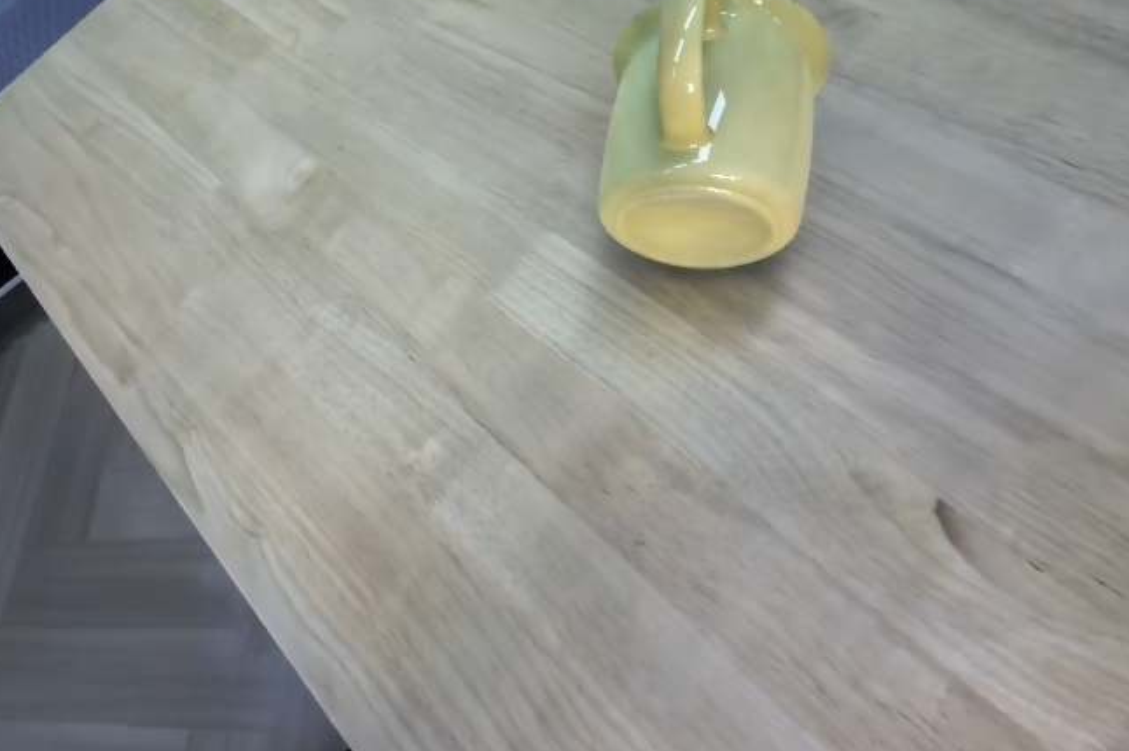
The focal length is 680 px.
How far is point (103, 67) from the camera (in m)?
0.532
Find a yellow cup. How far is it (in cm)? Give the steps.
Pixel: (736, 58)
Endpoints: (615, 104), (812, 141)
Size in pixels = √((812 − 615)² + (141 − 104)²) = 200 px
Actual size ≈ 8.2 cm
Depth = focal length × actual size / size in pixels = 680 × 8.2 / 200 = 27.9 cm
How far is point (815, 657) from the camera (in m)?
0.259
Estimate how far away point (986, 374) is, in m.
0.282
